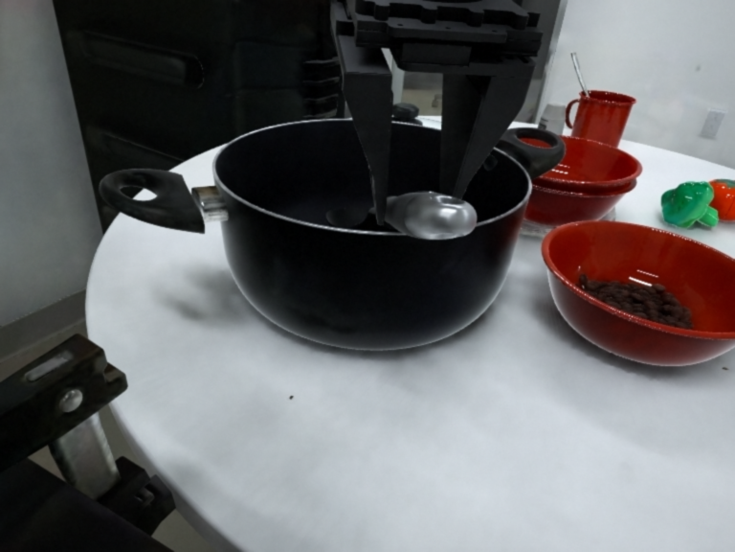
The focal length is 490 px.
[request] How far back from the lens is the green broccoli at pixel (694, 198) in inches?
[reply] 21.2 inches.
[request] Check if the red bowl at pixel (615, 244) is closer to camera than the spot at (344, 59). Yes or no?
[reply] No.
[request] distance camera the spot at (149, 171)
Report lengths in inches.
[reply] 13.2 inches.
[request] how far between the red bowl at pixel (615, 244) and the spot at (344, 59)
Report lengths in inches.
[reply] 13.0 inches.
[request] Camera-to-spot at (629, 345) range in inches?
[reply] 13.1 inches.
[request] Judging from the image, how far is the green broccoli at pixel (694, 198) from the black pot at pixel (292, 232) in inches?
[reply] 19.0 inches.
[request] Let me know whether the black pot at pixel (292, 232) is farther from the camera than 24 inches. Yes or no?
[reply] No.
